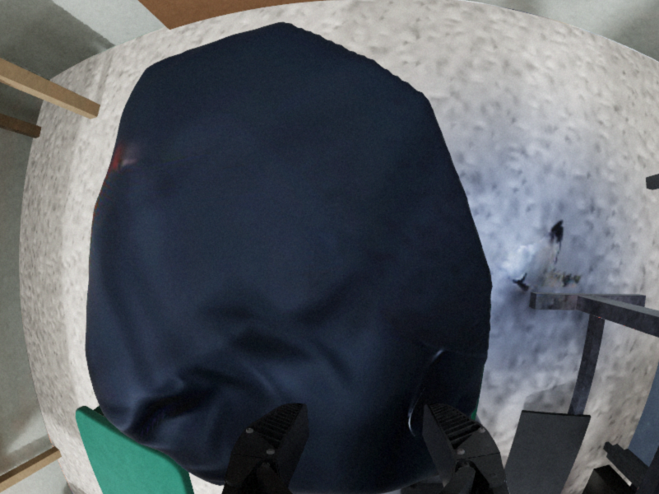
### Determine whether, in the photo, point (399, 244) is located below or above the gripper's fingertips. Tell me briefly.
Point (399, 244) appears above the gripper's fingertips in the photo.

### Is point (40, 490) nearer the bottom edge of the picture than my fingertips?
Yes.

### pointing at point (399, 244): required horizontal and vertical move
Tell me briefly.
You'd go 1.0 in to the right and 4.2 in up.

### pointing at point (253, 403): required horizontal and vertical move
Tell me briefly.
You'd go 3.7 in to the left and 1.1 in down.

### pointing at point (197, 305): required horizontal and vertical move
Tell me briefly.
You'd go 5.4 in to the left and 2.2 in up.

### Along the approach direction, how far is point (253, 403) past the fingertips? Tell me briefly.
1.8 in ahead.

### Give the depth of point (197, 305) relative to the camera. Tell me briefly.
Maybe 8.9 in.

